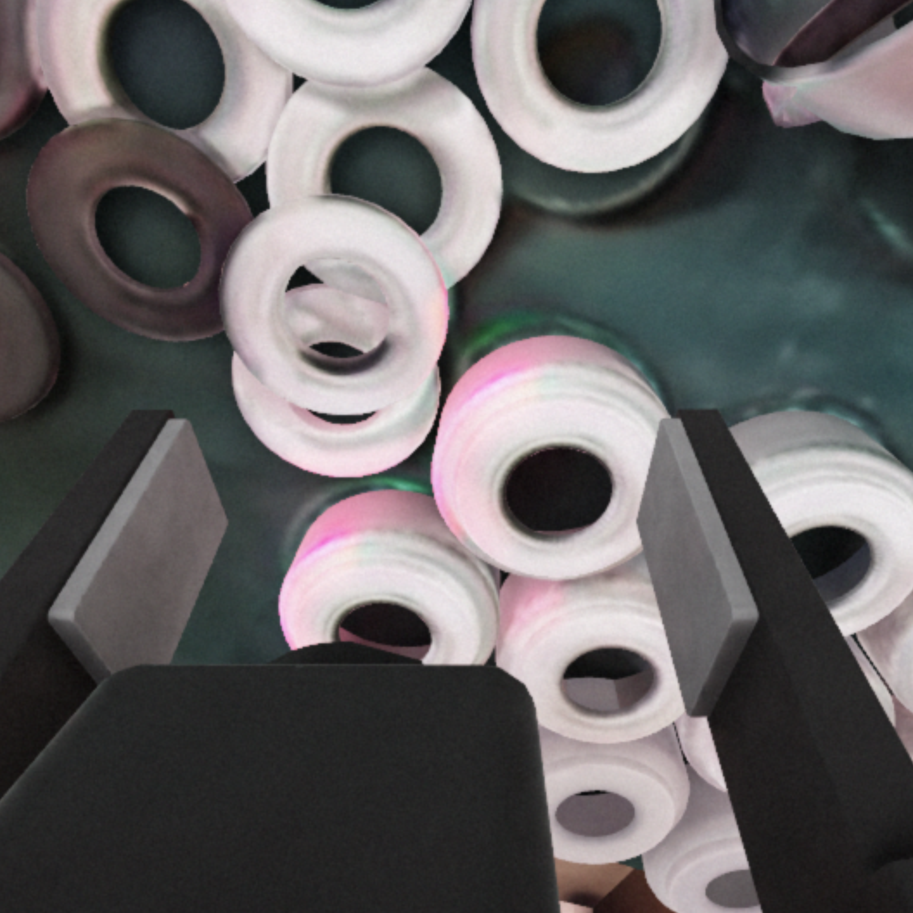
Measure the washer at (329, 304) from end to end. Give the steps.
Real size ≈ 5.8 cm
Edge pixels: (219, 304), (447, 304)
Size in pixels = 447 − 219 = 228 px
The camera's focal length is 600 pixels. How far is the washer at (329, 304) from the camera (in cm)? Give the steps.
Depth = focal length × real size ÷ size in pixels = 600 × 5.8 ÷ 228 = 15.3 cm
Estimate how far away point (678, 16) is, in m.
0.132
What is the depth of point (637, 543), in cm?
16.2
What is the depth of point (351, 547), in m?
0.172
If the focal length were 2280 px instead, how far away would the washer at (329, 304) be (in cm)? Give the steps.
Depth = focal length × real size ÷ size in pixels = 2280 × 5.8 ÷ 228 = 58.0 cm
